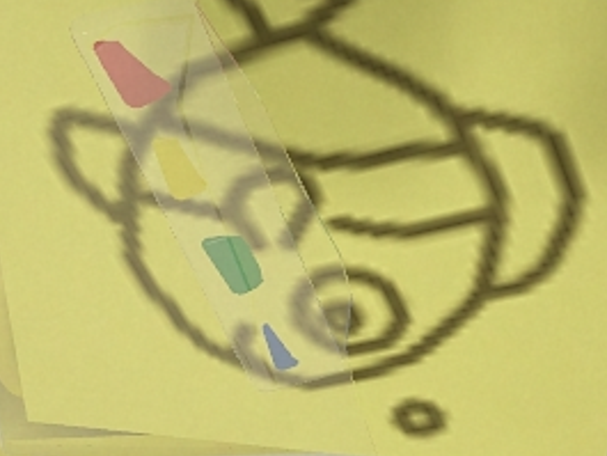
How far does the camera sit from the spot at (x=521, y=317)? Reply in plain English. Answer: Roughly 0.205 m from the viewpoint.
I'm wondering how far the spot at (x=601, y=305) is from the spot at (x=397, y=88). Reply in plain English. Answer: It comes to 0.042 m.
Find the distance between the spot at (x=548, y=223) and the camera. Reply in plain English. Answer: It's 0.194 m away.
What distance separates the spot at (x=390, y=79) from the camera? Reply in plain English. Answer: 0.184 m.
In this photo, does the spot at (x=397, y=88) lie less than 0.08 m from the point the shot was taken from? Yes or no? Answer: no
